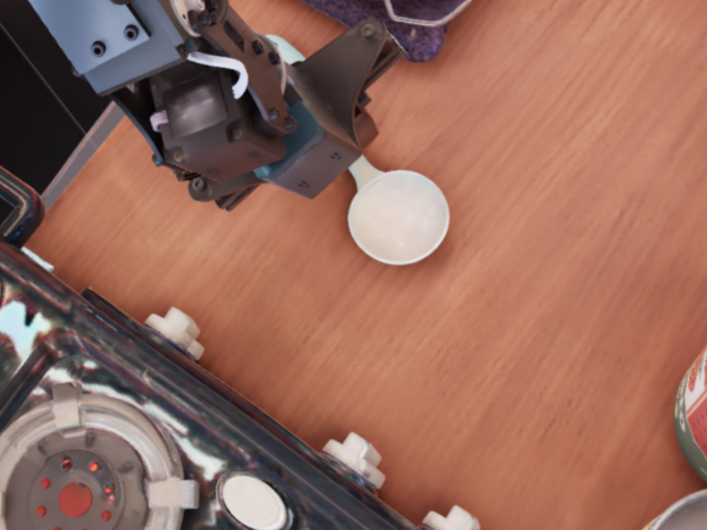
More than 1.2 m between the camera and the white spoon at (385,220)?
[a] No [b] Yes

[a] No

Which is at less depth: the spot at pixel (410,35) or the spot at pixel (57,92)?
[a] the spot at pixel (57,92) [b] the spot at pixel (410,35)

[b] the spot at pixel (410,35)

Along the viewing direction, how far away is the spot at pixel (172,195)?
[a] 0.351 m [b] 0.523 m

[b] 0.523 m

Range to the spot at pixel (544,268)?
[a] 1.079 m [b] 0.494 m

[b] 0.494 m

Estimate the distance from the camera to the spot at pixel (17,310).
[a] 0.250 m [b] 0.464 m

[b] 0.464 m

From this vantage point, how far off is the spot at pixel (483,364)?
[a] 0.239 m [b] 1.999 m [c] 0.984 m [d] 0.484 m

[d] 0.484 m

